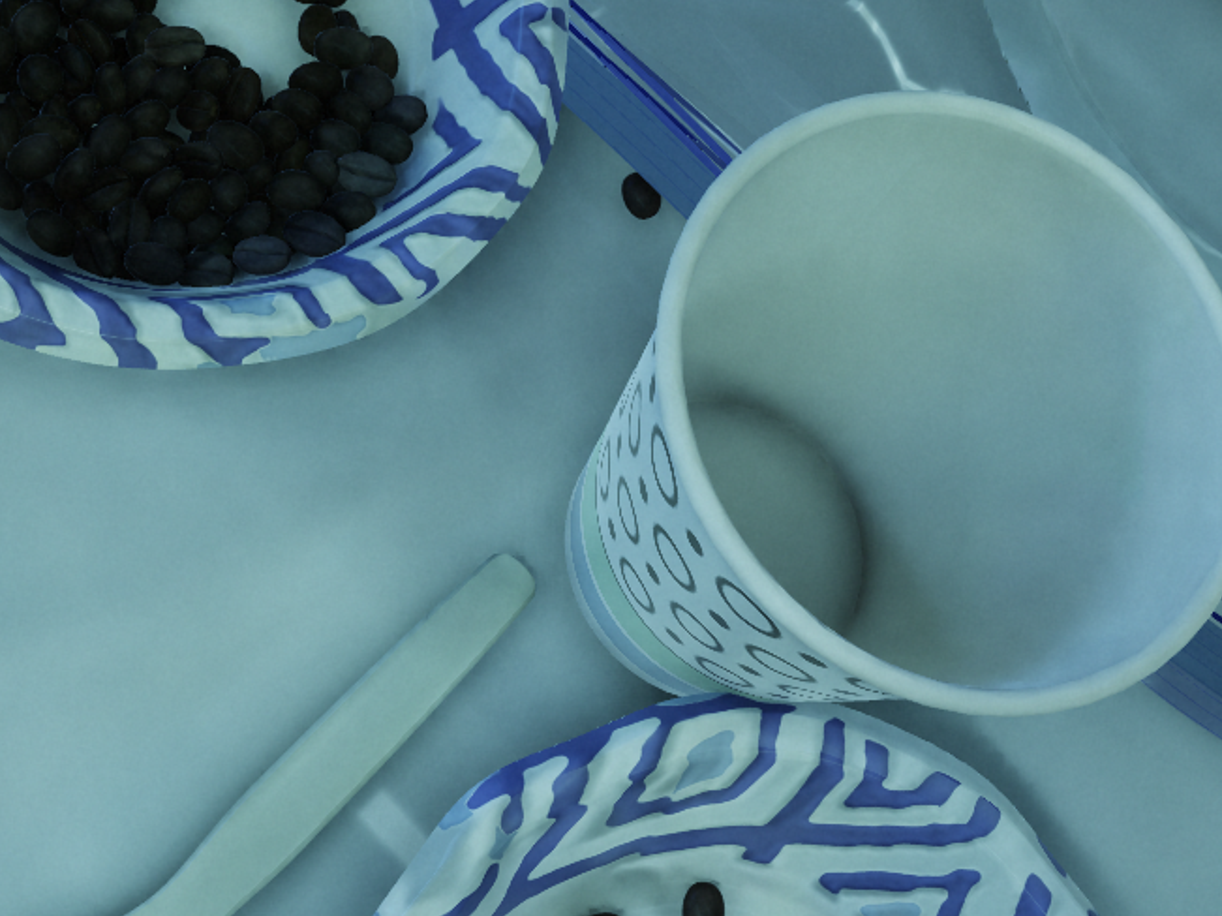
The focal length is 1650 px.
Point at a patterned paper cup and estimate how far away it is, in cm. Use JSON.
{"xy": [1003, 329], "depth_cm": 27.5}
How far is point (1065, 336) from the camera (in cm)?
26.4
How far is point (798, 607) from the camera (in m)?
0.209
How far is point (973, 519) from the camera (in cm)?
29.5
